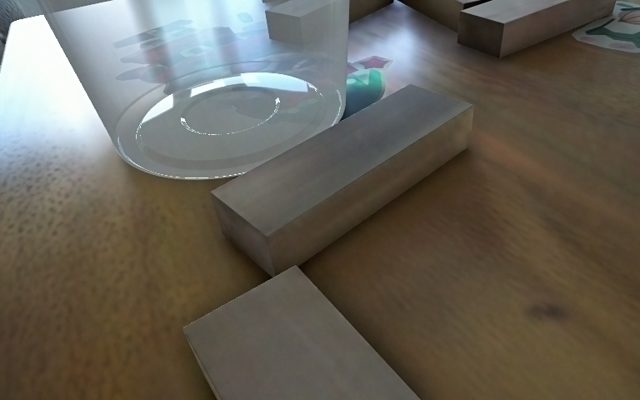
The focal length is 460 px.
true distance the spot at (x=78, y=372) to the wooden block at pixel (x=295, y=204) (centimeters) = 5.7
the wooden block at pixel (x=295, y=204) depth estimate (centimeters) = 10.7
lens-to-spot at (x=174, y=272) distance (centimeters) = 11.4
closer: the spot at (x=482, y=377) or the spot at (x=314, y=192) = spot at (x=482, y=377)
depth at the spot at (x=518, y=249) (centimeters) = 11.0
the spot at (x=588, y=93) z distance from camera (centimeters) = 16.4
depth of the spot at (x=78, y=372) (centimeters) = 9.5
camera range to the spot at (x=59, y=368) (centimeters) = 9.6
